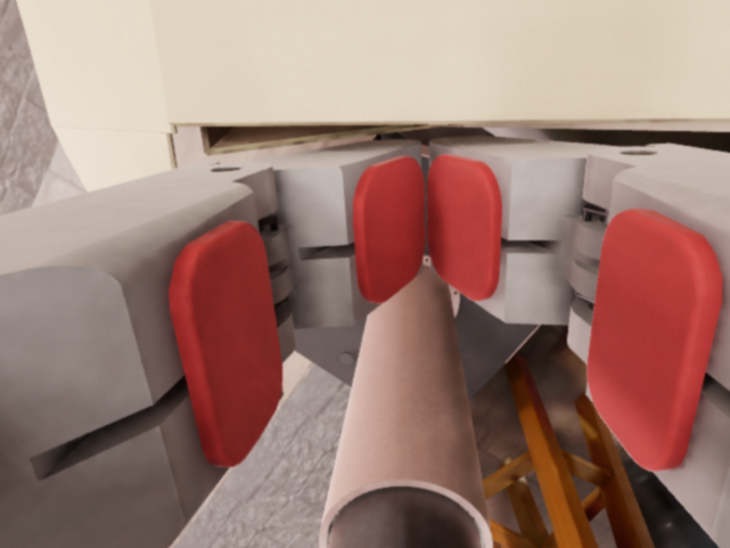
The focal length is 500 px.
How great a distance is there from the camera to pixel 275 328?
76 mm

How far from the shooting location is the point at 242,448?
0.218 feet

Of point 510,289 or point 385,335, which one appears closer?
point 510,289

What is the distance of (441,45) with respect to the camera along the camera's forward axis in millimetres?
101

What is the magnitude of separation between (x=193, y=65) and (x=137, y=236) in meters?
0.07

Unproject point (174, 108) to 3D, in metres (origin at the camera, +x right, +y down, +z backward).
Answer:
(-0.041, -0.035, -0.110)

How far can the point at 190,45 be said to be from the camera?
0.10 m

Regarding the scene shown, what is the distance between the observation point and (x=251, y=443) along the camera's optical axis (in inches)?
2.72

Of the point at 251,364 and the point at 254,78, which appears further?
the point at 254,78

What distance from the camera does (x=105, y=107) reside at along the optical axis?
12.4 cm

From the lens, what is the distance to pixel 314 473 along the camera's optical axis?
1.48 meters

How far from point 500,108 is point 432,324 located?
2.048 ft

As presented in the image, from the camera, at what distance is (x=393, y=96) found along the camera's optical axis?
0.10m

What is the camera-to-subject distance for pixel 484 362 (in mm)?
1030

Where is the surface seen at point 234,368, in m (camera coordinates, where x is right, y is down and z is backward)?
(-0.017, 0.012, -0.064)

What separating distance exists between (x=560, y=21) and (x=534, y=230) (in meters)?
0.04

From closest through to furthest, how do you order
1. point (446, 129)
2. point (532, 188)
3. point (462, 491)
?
1. point (532, 188)
2. point (462, 491)
3. point (446, 129)

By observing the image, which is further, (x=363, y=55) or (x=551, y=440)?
(x=551, y=440)

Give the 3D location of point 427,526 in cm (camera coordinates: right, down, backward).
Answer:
(4.9, 19.8, -38.2)

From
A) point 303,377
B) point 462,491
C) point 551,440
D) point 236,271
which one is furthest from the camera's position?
point 303,377

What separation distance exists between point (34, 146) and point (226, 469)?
1.42 meters

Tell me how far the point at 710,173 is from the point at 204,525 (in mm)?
1824

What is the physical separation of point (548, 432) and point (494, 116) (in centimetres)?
101.8
